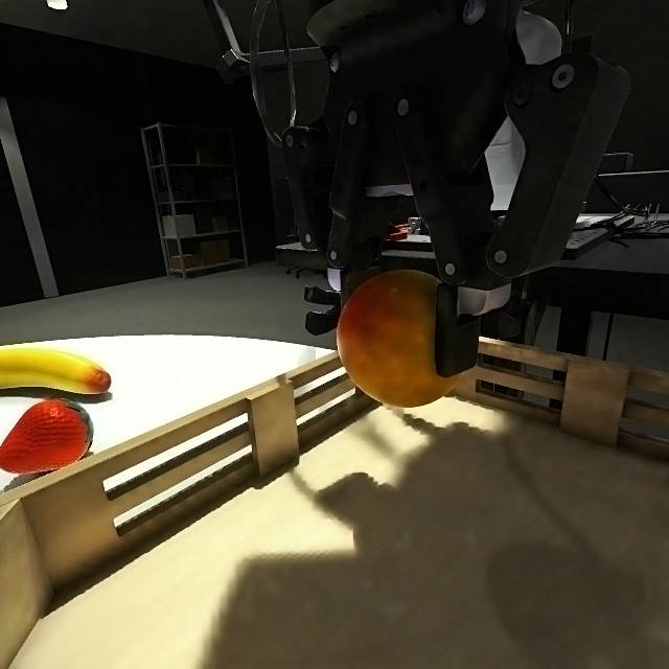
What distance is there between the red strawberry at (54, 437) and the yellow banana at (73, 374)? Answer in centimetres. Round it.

12cm

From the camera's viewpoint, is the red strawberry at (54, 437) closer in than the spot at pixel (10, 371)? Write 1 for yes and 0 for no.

1

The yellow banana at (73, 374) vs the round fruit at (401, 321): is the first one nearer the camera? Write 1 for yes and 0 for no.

0

